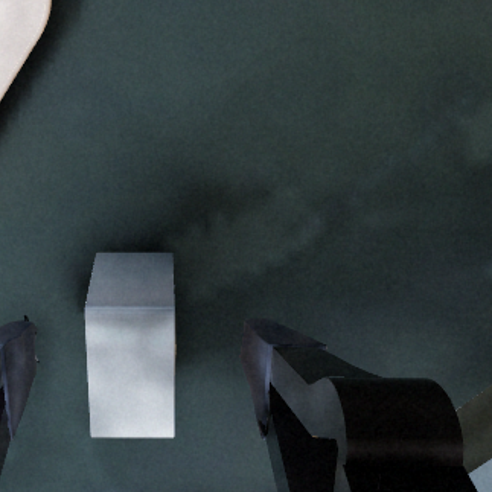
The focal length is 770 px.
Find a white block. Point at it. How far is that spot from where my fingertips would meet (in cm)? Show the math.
Where the fingertips would meet: at (138, 351), depth: about 19.3 cm
White block: at (134, 373), depth: about 18.5 cm
Forward = object depth - fingertip depth = 18.5 - 19.3 = -0.8 cm
Right of the fingertips: about -0.1 cm
Down from the fingertips: about 0.4 cm
Distance = sqrt(forward^2 + right^2 + down^2) = sqrt((-0.8)^2 + (-0.1)^2 + 0.4^2) = 0.9 cm
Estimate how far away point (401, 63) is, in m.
0.19
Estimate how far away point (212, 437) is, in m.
0.24
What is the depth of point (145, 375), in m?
0.18
